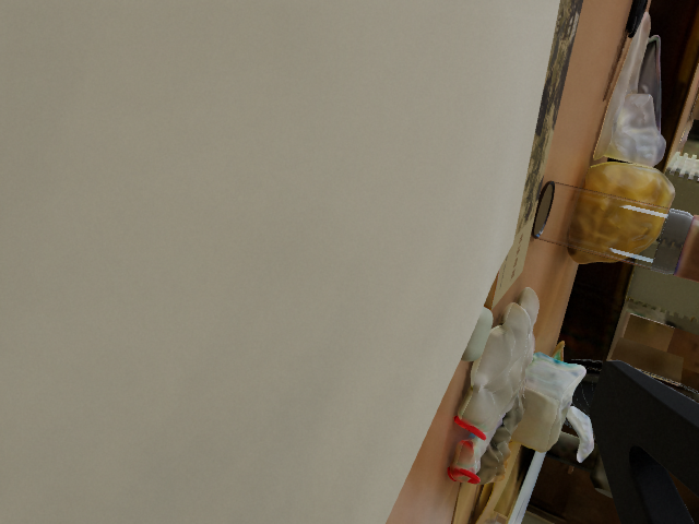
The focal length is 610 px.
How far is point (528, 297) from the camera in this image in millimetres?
707

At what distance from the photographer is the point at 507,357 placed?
617mm

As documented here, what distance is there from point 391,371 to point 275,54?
0.390 ft

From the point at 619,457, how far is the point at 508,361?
531mm

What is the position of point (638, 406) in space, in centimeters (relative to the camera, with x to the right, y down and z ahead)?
(4.6, 2.3, 9.7)

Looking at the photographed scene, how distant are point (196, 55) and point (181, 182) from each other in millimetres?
13

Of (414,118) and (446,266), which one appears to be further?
(446,266)

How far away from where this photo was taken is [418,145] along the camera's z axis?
0.497 feet

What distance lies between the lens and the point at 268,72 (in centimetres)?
7.8

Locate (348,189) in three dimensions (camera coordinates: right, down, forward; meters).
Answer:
(0.000, -0.014, 0.114)

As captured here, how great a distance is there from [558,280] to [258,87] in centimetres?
97.2

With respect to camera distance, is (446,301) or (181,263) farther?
(446,301)

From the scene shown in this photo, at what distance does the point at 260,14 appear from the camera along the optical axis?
7.3cm

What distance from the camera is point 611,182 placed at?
88.6 centimetres

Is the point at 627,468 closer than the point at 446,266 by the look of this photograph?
Yes

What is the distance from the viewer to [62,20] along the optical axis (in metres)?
0.048

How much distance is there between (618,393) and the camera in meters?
0.104
